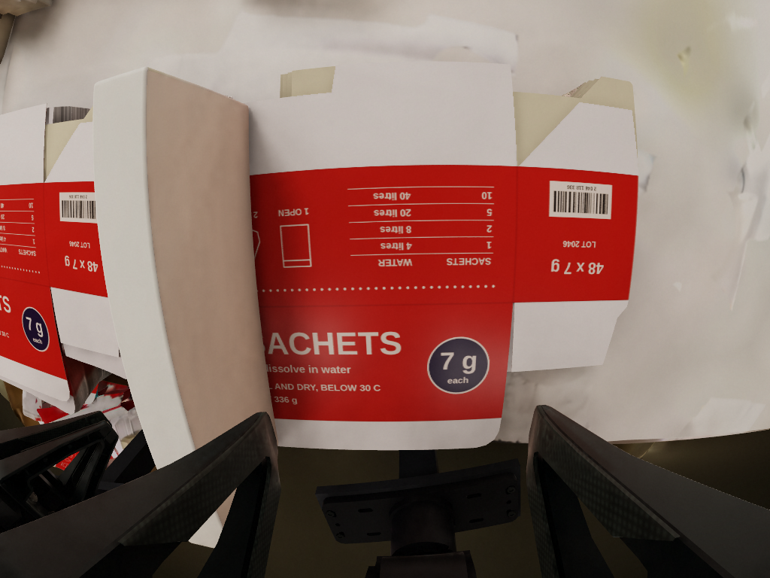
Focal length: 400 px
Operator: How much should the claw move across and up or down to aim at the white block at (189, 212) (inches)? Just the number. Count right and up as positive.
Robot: (-3.7, +1.6)
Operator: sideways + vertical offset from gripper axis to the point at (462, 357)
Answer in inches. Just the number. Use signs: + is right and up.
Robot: (+1.7, -2.8)
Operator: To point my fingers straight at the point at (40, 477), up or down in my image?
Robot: down
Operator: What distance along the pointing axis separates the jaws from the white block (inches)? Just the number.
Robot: 3.3
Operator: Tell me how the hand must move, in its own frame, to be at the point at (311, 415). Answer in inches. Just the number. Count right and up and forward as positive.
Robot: (-2.4, -4.7, +5.6)
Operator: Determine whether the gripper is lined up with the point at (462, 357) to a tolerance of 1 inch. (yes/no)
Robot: No.
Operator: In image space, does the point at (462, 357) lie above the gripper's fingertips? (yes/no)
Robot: Yes.
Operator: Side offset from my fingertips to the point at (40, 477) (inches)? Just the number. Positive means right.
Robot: -7.8
